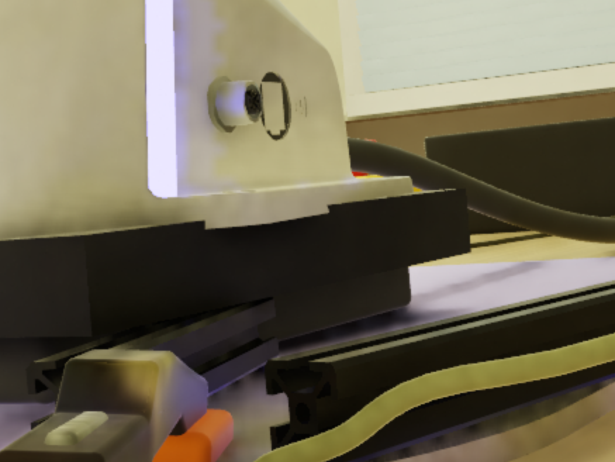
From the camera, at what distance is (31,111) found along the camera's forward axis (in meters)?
0.360

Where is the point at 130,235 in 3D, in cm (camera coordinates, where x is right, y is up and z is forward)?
(-4.5, -0.1, 33.8)

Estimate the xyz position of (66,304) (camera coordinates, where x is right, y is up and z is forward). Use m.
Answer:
(-0.060, -0.018, 0.329)

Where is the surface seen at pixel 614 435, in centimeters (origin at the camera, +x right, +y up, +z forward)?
(6.5, -4.4, 26.8)

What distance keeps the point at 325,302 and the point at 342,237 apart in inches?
1.91

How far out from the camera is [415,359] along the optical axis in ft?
0.829

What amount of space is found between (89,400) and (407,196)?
9.83 inches

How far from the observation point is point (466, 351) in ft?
0.864

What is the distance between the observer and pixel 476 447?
9.88 inches

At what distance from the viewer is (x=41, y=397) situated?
1.164ft

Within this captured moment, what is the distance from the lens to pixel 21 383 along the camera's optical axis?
1.174ft

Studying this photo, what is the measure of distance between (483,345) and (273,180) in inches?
6.93

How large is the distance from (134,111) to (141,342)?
0.280 feet

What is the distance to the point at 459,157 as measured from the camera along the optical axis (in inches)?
43.41

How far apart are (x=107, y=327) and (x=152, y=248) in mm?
26

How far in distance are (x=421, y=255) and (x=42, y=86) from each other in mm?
159

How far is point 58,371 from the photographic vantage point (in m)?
0.294

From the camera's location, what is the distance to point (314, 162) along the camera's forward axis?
0.462m
